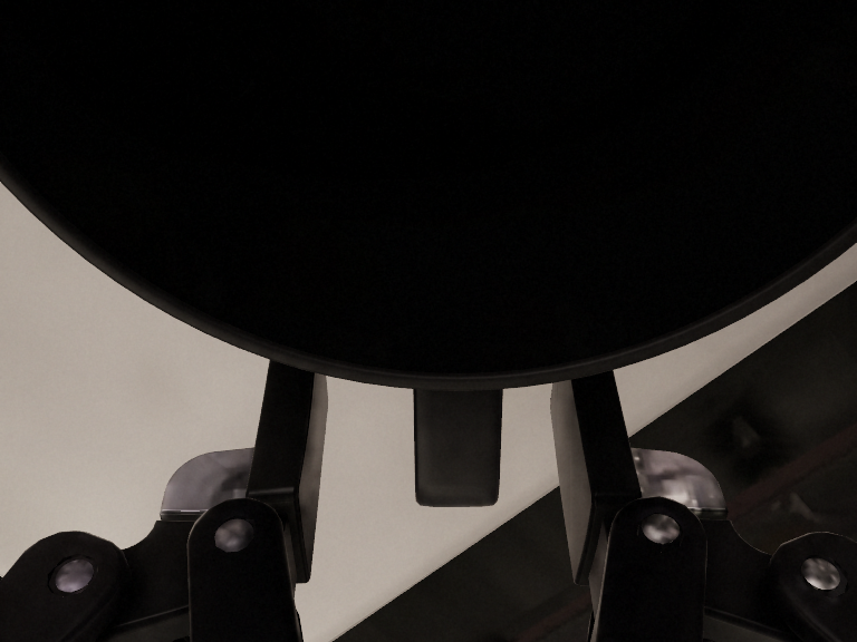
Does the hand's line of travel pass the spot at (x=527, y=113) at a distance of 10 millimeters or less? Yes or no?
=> no
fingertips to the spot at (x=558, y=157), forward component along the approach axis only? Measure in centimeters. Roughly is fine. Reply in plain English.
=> To be level with the spot at (x=558, y=157), the gripper must still advance 4 centimeters.
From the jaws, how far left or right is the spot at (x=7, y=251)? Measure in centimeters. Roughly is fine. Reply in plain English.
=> The side-to-side move that centers the gripper on the spot at (x=7, y=251) is 10 centimeters left.
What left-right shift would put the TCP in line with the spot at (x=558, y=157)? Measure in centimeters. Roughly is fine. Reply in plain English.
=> Compared with the fingertips, the spot at (x=558, y=157) sits off to the side by 2 centimeters right.
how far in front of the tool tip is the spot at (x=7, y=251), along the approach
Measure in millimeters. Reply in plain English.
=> In the pointing direction, the distance still to close between the jaws and the spot at (x=7, y=251) is 49 millimeters.
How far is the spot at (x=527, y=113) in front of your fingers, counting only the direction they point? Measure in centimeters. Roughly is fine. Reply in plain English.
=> Counting only the direction the gripper points, the spot at (x=527, y=113) is ahead of the jaw tips by 5 centimeters.
